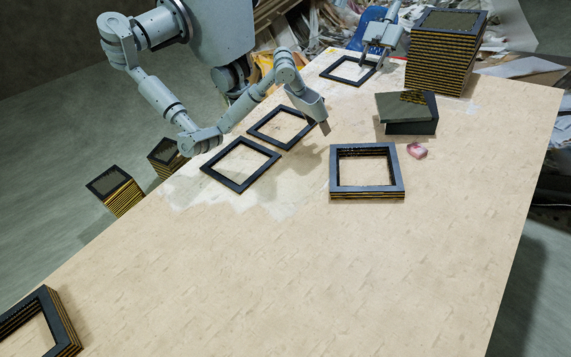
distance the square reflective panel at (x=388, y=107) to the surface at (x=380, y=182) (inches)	11.0
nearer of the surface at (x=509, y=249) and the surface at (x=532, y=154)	surface at (x=509, y=249)
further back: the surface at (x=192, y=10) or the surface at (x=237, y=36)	surface at (x=237, y=36)
